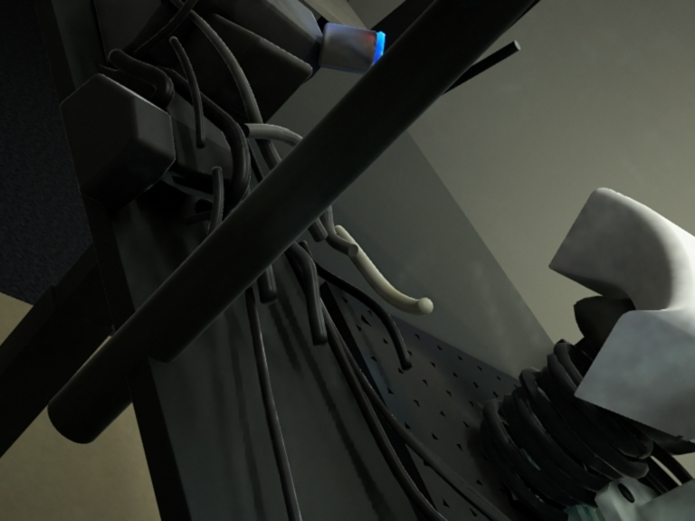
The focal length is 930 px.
Q1. Which one is closer up, the spot at pixel column 86, row 53 or the spot at pixel column 409, row 515?
A1. spot at pixel column 409, row 515

Q2. How far is the dark grey angular block at column 115, row 146 located from the spot at pixel column 471, row 324? Report lengths in centimetres. Just the number.
A2. 43.0

Q3. How much distance lies between the spot at pixel column 513, row 492 and the spot at pixel column 409, row 515, point to point? Report lengths in centimetres. Just the number.
A3. 8.7

Q4. Quick one: depth of the dark grey angular block at column 115, row 146? Report lengths in centimetres. Just the number.
A4. 43.9

